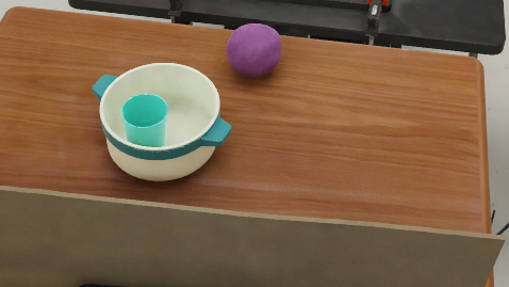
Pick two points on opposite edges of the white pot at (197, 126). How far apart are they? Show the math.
True span ≈ 12.2 cm
Opposite edges: (105, 136), (220, 105)
Span in pixels = √((220 - 105)² + (136 - 105)²) = 119 px
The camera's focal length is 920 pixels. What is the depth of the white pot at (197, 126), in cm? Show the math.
Distance = focal length · true span / span in pixels = 920 · 12.2 / 119 = 94.3 cm
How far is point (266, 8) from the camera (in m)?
1.26
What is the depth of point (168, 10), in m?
1.25
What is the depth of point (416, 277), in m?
0.81
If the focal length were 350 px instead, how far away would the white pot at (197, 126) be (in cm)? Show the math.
Distance = focal length · true span / span in pixels = 350 · 12.2 / 119 = 35.9 cm
